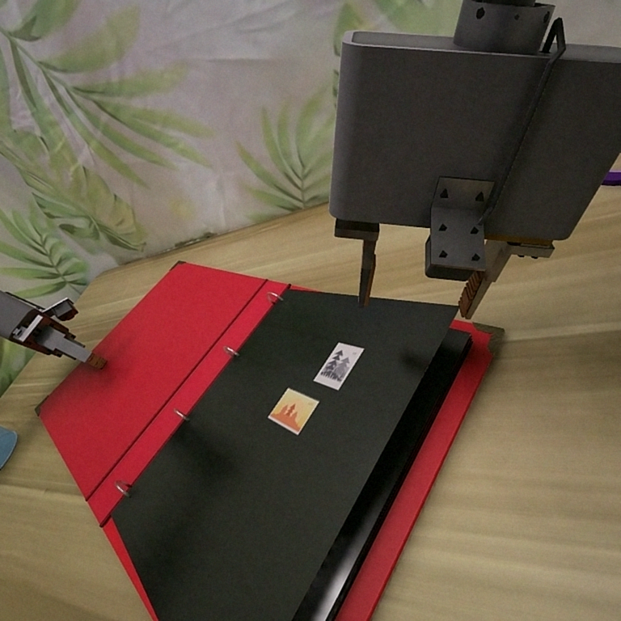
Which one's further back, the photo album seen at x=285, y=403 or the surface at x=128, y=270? surface at x=128, y=270
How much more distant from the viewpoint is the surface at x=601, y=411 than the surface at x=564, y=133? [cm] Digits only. 6.9
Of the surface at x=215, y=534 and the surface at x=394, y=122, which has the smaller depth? surface at x=394, y=122
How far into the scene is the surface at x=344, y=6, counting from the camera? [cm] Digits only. 39.8
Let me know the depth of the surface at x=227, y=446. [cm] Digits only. 31.4
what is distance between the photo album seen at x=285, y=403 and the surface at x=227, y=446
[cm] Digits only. 6.2
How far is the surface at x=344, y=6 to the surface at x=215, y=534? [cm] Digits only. 51.2
